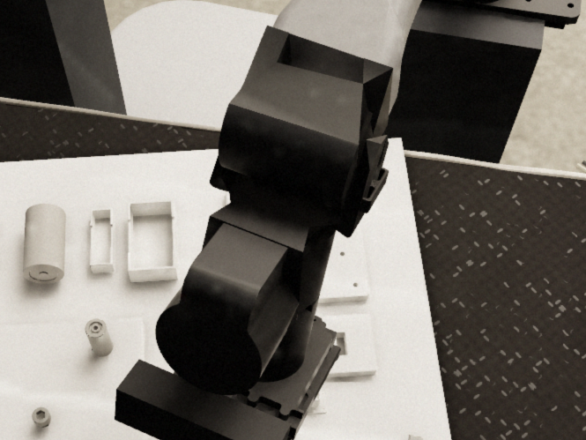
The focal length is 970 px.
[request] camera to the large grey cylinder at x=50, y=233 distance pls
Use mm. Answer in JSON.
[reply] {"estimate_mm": 781}
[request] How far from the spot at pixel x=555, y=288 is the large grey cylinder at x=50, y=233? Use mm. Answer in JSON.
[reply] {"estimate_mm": 415}
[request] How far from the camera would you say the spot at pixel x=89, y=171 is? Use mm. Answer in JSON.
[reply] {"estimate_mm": 850}
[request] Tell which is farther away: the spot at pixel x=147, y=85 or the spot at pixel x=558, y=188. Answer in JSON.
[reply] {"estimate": "spot at pixel x=147, y=85"}
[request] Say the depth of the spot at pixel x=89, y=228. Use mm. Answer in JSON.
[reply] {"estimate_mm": 820}
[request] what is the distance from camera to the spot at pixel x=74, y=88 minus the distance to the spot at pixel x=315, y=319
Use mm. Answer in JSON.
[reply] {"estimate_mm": 535}
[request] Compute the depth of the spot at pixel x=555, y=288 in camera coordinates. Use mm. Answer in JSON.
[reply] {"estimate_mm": 808}
